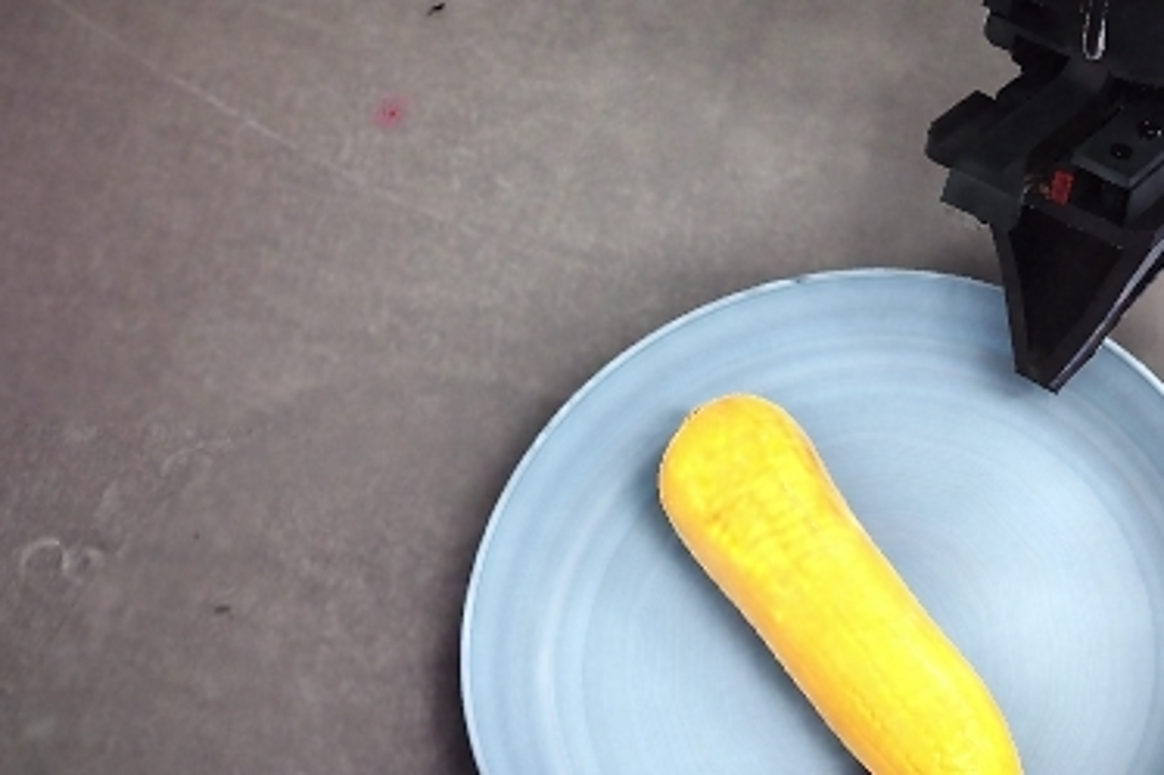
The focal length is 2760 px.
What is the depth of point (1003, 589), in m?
0.700
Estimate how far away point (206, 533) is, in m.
0.741
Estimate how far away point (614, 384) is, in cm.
72.0
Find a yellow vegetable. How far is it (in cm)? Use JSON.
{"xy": [835, 630], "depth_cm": 65.9}
